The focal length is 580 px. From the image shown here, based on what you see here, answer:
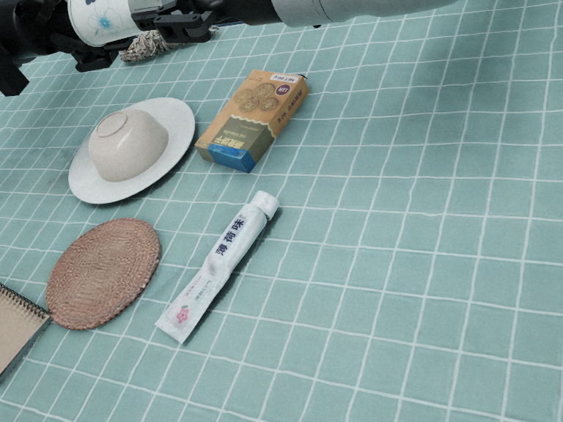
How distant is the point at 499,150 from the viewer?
1.945ft

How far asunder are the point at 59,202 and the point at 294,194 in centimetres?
37.3

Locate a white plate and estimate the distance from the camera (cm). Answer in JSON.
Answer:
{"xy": [176, 113], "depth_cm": 84.3}

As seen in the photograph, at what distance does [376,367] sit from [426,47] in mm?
439

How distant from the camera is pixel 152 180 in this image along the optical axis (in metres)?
0.755

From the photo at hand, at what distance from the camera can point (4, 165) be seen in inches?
37.57

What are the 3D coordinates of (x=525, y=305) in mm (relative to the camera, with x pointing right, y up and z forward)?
(205, -79, 483)

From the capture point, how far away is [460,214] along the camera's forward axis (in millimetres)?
563

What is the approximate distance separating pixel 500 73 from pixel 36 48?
0.553 meters

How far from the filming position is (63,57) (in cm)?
113.9

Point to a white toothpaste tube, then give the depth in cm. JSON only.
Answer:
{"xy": [192, 300], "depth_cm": 60.3}

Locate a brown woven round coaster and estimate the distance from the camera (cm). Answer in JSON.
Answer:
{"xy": [95, 257], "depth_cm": 71.0}

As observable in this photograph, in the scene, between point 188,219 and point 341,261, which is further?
point 188,219

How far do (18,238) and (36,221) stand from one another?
1.29 inches

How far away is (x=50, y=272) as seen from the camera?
0.736 m

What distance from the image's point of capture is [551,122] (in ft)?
1.950

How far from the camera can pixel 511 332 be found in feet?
1.548

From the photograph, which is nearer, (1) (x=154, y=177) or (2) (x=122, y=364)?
(2) (x=122, y=364)

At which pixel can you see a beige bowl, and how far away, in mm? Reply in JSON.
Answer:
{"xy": [142, 134], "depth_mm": 782}

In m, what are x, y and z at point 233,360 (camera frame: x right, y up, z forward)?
(-0.046, -0.143, 0.551)

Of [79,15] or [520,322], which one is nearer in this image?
[520,322]
